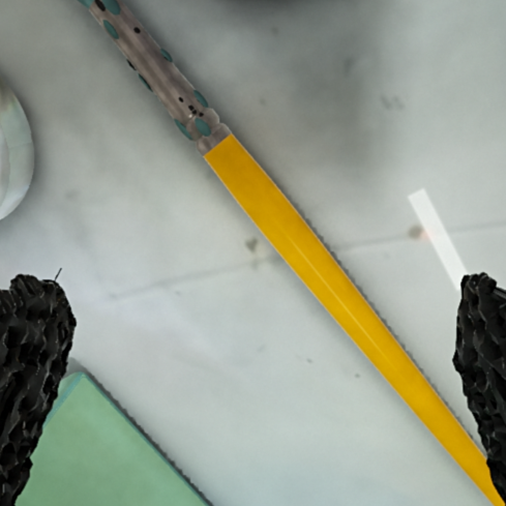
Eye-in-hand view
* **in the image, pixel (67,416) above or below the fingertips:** Below.
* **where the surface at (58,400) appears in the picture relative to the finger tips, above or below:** Below.
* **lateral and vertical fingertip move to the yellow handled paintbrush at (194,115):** 2.1 cm to the left; 2.3 cm up.
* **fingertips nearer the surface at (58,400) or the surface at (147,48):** The surface at (147,48).
